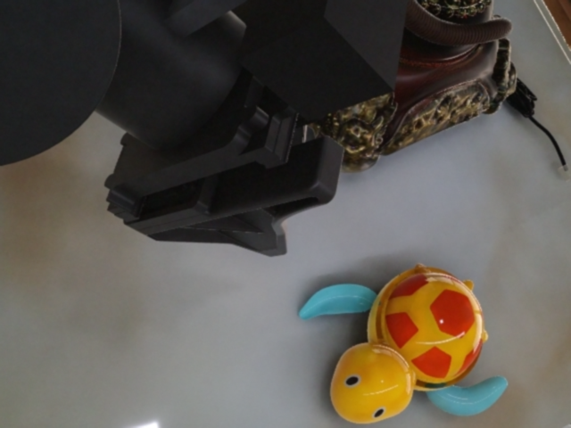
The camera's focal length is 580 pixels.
From the viewpoint, the bundled black cable located at 524,100 is farther than the toy turtle located at 405,352 by approximately one hundred sixty millimetres.
The distance between the lens and the point at 310,399 is three hundred twenty-eight millimetres.
Measured in 3D, the distance from the toy turtle located at 405,352 to the bundled black cable located at 524,100 is two hundred sixty-seven millimetres.
Measured from the camera, the point at 362,218 is three hundred ninety-one millimetres away.
The distance from the camera to the point at 262,87 comes out to one hundred eighty-nine millimetres.
Relative to the camera, the point at 286,0 sits at a depth of one hundred twenty-five millimetres.
